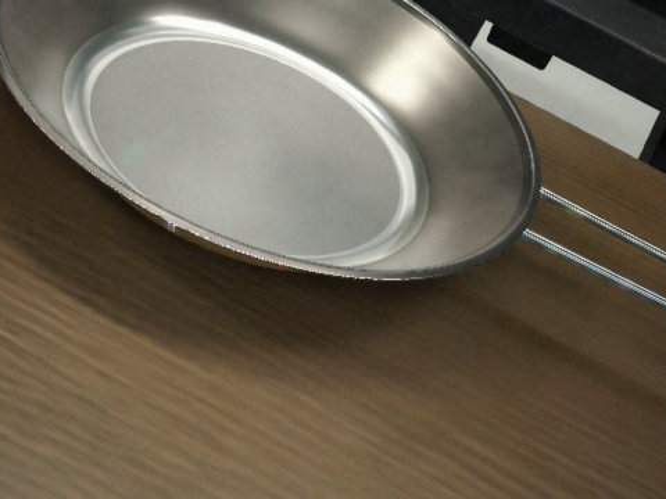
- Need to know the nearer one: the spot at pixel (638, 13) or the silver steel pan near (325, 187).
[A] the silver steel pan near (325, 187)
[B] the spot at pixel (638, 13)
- [A] the silver steel pan near (325, 187)
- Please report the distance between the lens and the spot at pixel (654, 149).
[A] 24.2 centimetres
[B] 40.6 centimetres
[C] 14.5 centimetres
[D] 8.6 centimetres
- [B] 40.6 centimetres
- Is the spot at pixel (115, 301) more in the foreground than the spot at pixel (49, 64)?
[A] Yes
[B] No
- [A] Yes
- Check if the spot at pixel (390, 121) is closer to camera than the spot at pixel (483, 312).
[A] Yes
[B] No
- [B] No
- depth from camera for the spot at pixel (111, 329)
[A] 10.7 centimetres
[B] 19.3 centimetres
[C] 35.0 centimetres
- [B] 19.3 centimetres
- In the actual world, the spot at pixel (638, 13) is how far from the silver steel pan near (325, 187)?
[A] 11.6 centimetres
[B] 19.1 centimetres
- [B] 19.1 centimetres
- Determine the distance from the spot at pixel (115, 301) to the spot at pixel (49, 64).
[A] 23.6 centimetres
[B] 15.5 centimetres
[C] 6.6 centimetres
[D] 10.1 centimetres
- [C] 6.6 centimetres
